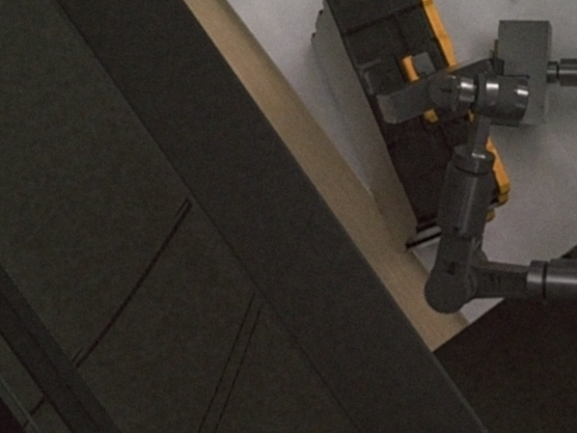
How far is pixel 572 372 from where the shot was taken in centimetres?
541.4

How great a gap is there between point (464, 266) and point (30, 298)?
1348 mm

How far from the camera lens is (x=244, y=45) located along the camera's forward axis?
483.5cm

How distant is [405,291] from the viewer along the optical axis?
15.684 feet

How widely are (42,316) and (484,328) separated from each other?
824 mm

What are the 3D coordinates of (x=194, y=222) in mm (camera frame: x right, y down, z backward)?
(-175, 12, -5416)

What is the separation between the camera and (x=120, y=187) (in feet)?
17.78

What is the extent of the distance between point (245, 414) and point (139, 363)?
0.22 meters

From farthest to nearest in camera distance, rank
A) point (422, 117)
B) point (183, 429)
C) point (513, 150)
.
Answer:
point (183, 429) → point (513, 150) → point (422, 117)

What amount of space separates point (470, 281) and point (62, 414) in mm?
976

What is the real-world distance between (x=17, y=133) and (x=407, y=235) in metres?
1.09

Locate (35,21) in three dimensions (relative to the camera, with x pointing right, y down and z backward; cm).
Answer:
(-47.6, -36.8, -546.2)

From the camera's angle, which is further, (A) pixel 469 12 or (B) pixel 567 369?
(B) pixel 567 369

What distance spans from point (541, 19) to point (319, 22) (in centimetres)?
42.4

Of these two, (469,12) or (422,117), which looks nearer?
(422,117)

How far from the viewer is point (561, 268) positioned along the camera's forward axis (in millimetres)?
4256

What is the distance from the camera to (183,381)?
536.3 centimetres

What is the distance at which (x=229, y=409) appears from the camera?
5.36 meters

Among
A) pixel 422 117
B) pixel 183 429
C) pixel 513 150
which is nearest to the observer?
pixel 422 117

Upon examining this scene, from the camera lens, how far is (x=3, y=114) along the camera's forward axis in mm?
5427

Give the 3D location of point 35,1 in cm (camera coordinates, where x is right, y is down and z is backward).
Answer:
(-47.7, -40.5, -546.9)

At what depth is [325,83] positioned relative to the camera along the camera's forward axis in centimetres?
481.1

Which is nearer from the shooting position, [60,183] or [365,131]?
[365,131]
